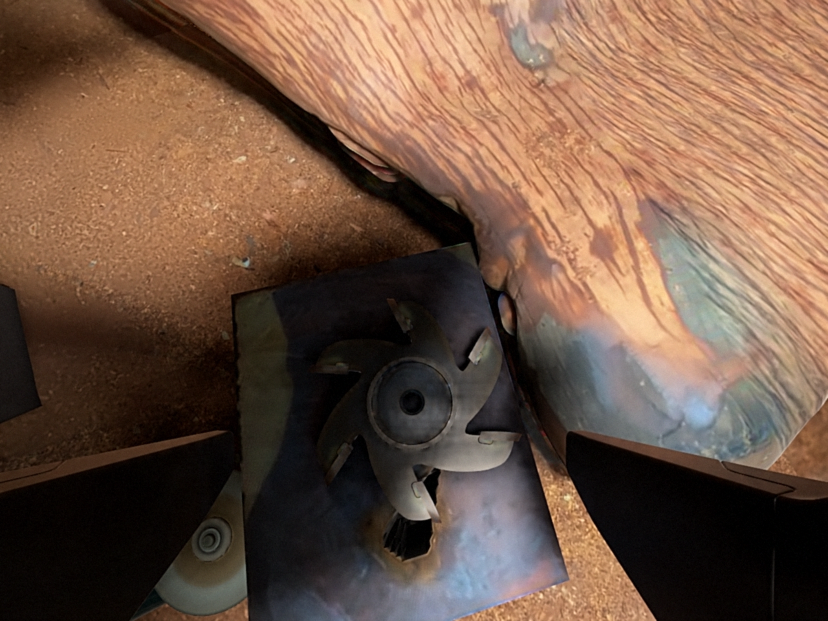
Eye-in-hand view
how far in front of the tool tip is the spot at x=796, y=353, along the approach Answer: about 10.0 centimetres
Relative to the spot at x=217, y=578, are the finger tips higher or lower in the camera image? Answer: higher
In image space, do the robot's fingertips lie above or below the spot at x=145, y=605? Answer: above
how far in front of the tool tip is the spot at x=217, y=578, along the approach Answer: about 16.1 centimetres
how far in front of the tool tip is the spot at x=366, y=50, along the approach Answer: about 17.1 centimetres
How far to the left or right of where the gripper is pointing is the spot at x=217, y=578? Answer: 13.5 centimetres left
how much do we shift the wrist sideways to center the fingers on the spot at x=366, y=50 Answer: 3.0 centimetres left
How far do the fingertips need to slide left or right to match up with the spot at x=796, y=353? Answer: 20.6 centimetres right
